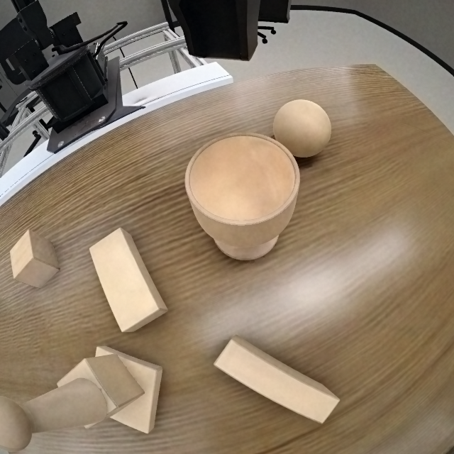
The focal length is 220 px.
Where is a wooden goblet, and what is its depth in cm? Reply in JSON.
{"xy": [242, 212], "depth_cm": 11.9}
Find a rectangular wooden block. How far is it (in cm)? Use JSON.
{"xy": [236, 362], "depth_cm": 8.4}
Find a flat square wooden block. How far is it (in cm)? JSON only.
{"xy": [147, 409], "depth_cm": 9.2}
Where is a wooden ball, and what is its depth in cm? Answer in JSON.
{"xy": [306, 140], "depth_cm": 12.8}
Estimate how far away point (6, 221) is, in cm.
17.3
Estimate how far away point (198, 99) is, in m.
0.199
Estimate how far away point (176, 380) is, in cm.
10.6
